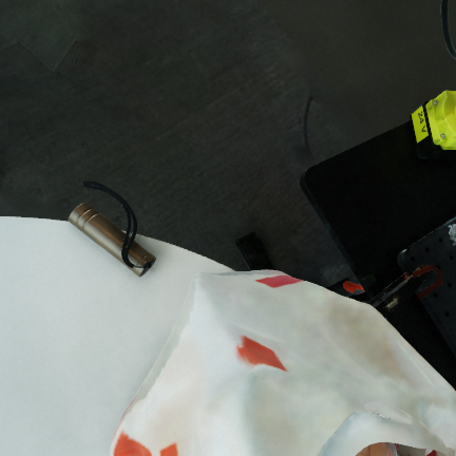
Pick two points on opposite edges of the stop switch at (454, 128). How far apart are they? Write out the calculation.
Physical size ≈ 9.3 cm
Edges: (453, 90), (455, 159)
Size in the image = √((455 - 453)² + (159 - 90)²) = 69 px
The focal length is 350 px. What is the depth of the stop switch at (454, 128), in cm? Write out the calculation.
Distance = focal length × physical size / size in the image = 350 × 9.3 / 69 = 47.2 cm
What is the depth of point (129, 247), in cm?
33.2
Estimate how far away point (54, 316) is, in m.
0.34
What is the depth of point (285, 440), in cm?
17.0
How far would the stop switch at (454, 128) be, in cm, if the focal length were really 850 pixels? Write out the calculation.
Distance = focal length × physical size / size in the image = 850 × 9.3 / 69 = 114.6 cm
